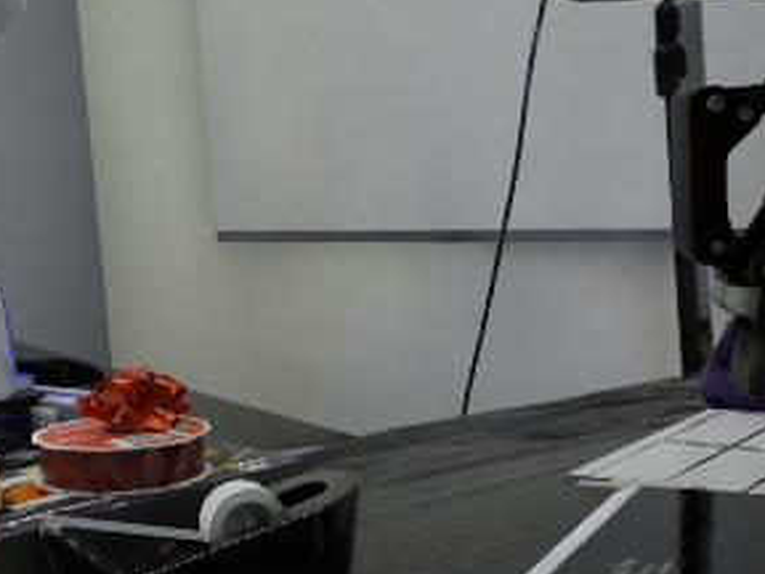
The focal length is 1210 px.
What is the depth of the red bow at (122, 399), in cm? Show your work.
Real span ~ 6.4 cm
Opposite edges: (74, 399), (188, 399)
Apparent span = 188 - 74 = 114 px
Distance from the camera = focal length * real span / apparent span = 1210 * 6.4 / 114 = 67.9 cm
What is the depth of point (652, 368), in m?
1.25
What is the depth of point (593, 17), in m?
1.25
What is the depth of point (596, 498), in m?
0.76
